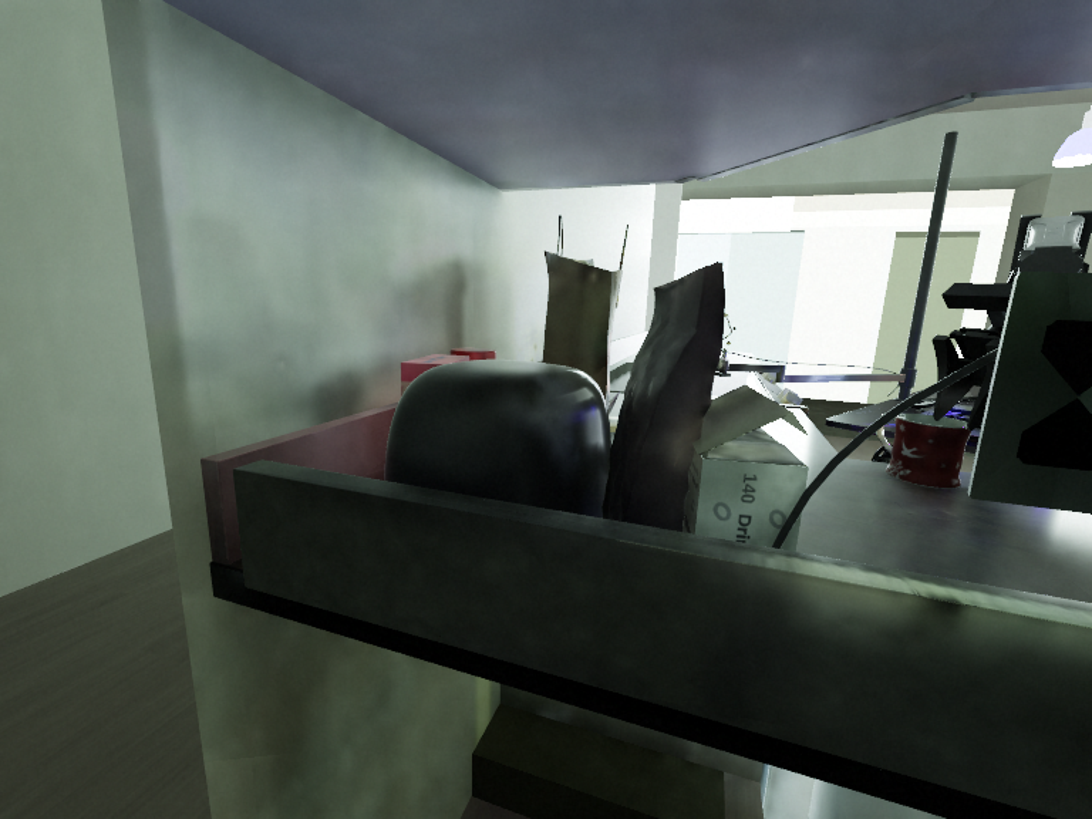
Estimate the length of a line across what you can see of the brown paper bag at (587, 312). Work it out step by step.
True size: about 11.4 cm
Edge pixels: (547, 308), (614, 315)
Size in the image = sqrt((614 - 547)^2 + (315 - 308)^2) = 67 px
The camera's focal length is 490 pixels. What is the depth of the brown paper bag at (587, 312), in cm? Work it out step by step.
Depth = focal length * true size / size in the image = 490 * 11.4 / 67 = 83.4 cm
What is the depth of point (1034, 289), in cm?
22.5
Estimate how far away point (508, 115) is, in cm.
58.0
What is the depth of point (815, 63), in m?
0.436
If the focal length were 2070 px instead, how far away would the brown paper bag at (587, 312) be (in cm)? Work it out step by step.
Depth = focal length * true size / size in the image = 2070 * 11.4 / 67 = 352.2 cm
